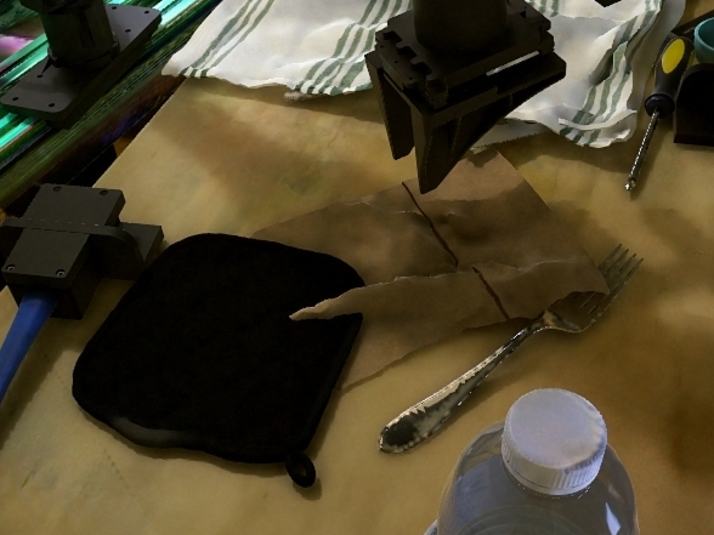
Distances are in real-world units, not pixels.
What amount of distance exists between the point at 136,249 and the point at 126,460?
14.9 cm

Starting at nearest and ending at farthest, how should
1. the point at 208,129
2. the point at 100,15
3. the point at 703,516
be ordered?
the point at 703,516 → the point at 208,129 → the point at 100,15

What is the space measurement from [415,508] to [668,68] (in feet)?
1.459

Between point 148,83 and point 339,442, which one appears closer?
point 339,442

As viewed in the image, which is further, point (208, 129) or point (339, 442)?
point (208, 129)

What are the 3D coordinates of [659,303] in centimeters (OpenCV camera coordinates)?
(19.6, 2.4, 53.8)

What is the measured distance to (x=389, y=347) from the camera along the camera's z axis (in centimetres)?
51.7

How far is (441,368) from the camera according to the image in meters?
0.507

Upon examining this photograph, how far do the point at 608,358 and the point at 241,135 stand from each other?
1.151 feet

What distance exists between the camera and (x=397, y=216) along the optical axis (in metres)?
0.594

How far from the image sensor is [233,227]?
60.7 centimetres

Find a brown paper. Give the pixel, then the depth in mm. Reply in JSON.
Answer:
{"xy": [414, 239], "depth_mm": 574}

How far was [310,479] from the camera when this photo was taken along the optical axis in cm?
44.5

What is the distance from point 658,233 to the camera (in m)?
0.584

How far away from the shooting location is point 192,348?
51.3 cm

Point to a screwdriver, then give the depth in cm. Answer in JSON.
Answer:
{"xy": [661, 101], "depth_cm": 66.3}

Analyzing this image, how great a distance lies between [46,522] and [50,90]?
1.541 feet

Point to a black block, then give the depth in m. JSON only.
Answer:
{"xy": [86, 227], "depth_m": 0.547}

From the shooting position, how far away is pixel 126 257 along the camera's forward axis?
55.4 cm

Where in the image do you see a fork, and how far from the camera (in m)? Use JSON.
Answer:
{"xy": [429, 417], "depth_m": 0.477}

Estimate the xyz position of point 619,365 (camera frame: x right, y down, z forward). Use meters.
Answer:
(0.159, 0.060, 0.503)
